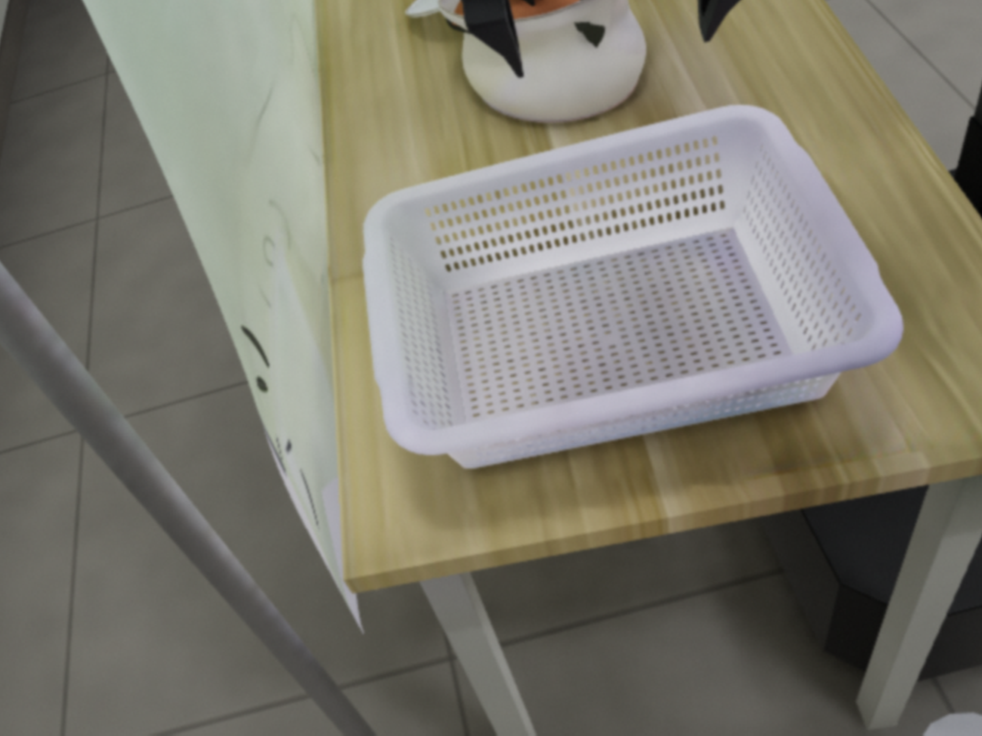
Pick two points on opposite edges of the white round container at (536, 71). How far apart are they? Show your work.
Real size ≈ 17.5 cm
Edges: (476, 91), (644, 37)
Size in the image = √((644 - 476)² + (91 - 37)²) = 176 px
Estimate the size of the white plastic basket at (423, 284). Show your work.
Real size ≈ 35.5 cm
Edges: (371, 341), (857, 233)
Size in the image = √((857 - 371)² + (341 - 233)²) = 498 px
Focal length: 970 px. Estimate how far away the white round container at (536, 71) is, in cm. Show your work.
Depth = focal length · real size / size in the image = 970 · 17.5 / 176 = 96.4 cm
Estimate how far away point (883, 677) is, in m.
1.093
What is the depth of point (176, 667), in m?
1.489
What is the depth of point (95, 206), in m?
2.301
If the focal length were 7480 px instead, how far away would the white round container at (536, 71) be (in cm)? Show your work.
Depth = focal length · real size / size in the image = 7480 · 17.5 / 176 = 743.8 cm
